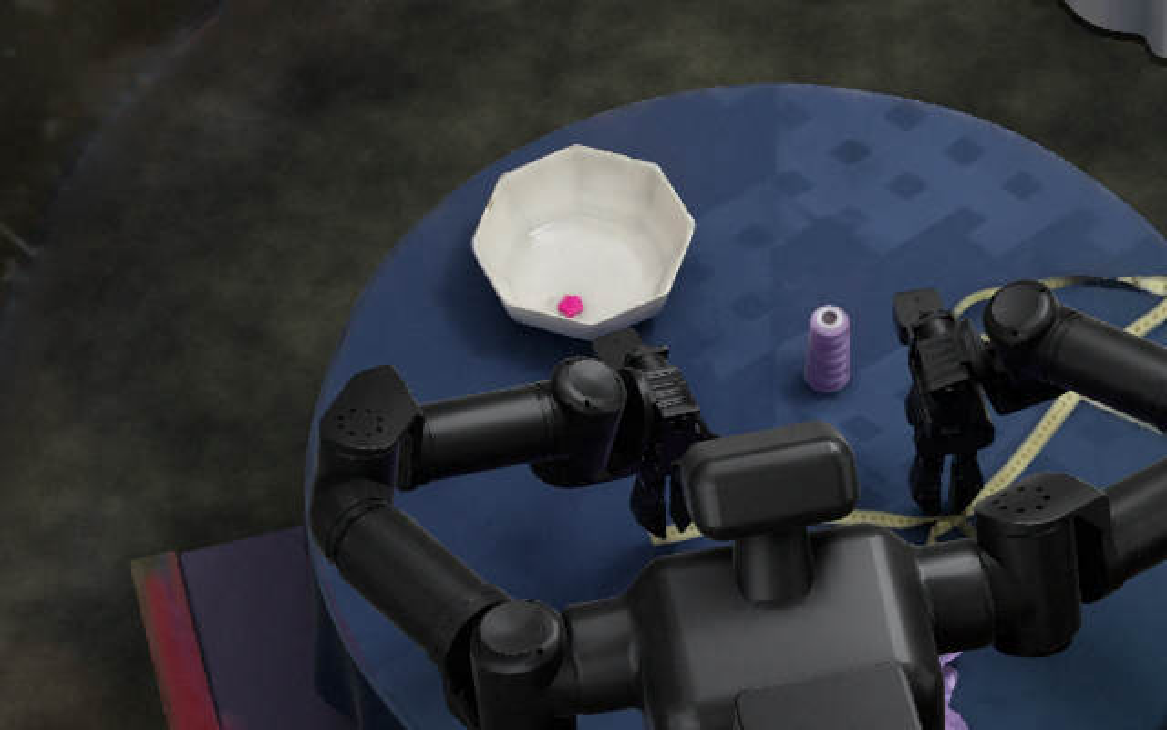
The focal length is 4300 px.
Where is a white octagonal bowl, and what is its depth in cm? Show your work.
Position in the image: (571, 216)
Edge pixels: (483, 215), (680, 267)
Apparent size = √((680 − 483)² + (267 − 215)²) = 204 px
True size ≈ 21.9 cm
Distance = focal length × true size / apparent size = 4300 × 21.9 / 204 = 461.6 cm
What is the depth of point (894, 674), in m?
3.652
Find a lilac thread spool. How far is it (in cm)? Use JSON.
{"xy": [830, 356], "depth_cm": 450.8}
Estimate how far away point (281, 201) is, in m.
5.700
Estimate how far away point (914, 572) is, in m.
3.826
